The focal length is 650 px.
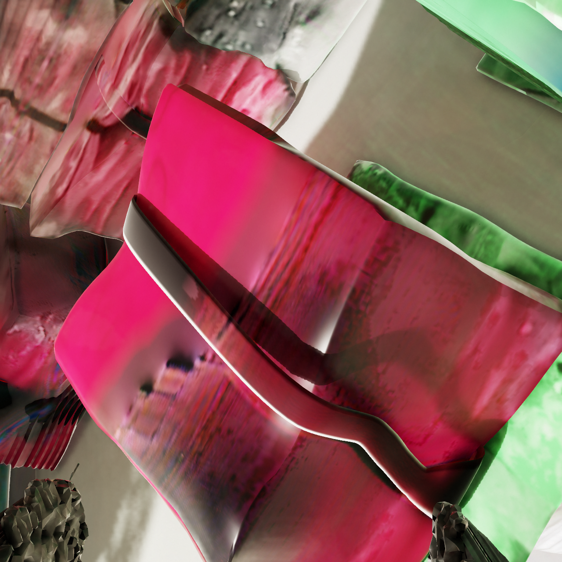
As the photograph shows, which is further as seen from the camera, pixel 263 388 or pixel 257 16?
pixel 257 16

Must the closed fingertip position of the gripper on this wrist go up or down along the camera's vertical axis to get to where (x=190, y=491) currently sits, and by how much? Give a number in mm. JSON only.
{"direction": "down", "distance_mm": 52}

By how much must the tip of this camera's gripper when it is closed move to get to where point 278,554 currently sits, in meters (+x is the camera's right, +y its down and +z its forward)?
(0.003, 0.077, 0.174)

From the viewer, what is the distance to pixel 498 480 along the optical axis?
285mm

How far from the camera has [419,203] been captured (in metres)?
0.374

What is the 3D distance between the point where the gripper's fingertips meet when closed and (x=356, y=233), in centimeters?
13.4

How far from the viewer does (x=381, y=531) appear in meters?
0.287

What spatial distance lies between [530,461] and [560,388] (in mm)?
34

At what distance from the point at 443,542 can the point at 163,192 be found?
28.2 cm

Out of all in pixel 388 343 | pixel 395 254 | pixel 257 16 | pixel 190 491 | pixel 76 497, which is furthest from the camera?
pixel 257 16

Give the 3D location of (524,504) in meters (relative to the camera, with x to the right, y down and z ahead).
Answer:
(0.102, 0.094, 0.274)

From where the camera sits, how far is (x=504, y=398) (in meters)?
0.282

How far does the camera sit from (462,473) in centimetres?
28.0

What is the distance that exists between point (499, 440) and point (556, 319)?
0.197 feet

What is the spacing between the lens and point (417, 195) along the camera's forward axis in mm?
378

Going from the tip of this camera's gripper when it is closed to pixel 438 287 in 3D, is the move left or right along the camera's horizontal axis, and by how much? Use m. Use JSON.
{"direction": "right", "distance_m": 0.061}

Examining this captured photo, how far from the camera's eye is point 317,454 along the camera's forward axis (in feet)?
0.844

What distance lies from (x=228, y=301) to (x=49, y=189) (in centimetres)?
30.9

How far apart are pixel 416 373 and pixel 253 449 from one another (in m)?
0.070

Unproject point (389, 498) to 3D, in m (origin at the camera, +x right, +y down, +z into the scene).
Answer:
(0.047, 0.095, 0.284)

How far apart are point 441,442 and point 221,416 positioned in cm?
9.7

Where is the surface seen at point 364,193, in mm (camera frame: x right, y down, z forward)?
(29, -30, 225)

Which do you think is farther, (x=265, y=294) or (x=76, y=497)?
(x=265, y=294)

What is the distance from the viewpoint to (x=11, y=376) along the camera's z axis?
1.962 ft

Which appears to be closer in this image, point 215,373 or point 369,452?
point 369,452

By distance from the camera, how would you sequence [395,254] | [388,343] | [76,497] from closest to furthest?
[76,497] < [395,254] < [388,343]

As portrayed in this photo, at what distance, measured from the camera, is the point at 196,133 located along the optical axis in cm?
32.6
